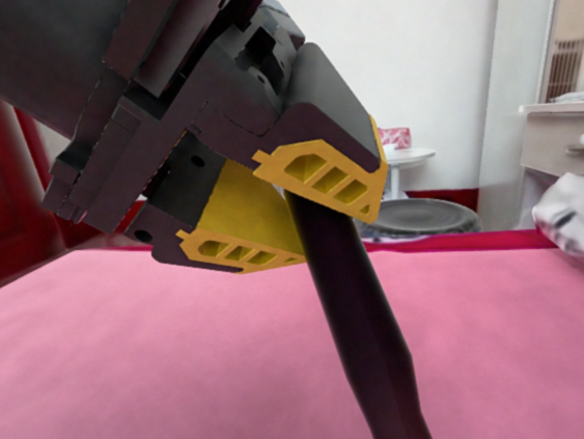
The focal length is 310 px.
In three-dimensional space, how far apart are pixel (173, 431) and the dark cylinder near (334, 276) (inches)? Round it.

5

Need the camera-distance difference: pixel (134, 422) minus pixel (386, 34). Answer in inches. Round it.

-55

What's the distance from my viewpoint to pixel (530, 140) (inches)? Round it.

36

